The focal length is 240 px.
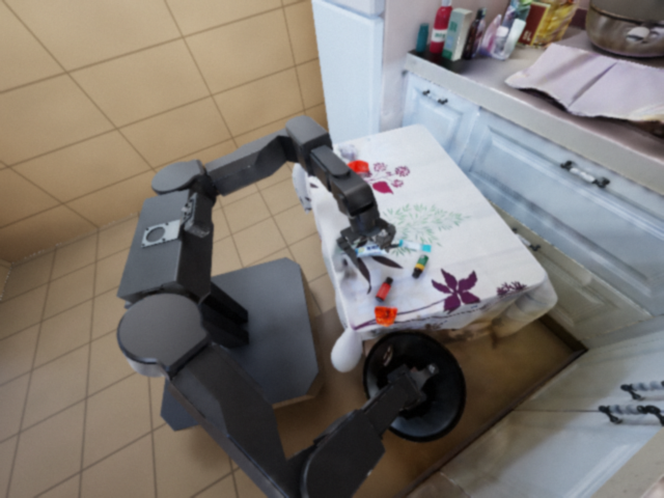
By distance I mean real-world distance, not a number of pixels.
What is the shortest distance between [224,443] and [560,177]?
114.1 centimetres

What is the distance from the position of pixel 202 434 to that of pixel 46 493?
2.157ft

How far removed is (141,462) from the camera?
3.379 ft

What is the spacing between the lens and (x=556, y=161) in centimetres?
78.4

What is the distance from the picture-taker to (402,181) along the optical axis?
91.2cm

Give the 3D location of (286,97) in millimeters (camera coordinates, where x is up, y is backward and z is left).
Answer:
(1125, -1809, 334)

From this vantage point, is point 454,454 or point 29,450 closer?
point 454,454

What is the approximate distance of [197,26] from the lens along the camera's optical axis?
4.387 ft

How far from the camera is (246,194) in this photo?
6.129 feet

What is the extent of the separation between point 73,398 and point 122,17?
188.9 cm

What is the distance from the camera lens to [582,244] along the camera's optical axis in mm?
840

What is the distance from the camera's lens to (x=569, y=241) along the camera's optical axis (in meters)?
0.87

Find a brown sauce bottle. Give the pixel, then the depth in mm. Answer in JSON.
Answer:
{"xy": [478, 26], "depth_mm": 875}

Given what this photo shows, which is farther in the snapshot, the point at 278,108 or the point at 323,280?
the point at 278,108

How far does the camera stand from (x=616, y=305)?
32.81 inches

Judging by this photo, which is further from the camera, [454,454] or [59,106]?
[59,106]

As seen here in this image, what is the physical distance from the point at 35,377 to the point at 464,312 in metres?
2.08

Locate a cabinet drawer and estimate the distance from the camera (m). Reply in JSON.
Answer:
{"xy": [588, 218], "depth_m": 0.782}

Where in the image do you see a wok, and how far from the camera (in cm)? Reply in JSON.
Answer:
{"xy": [608, 31], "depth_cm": 68.5}

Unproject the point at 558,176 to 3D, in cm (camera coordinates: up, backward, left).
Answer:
(23.6, -80.1, -74.3)
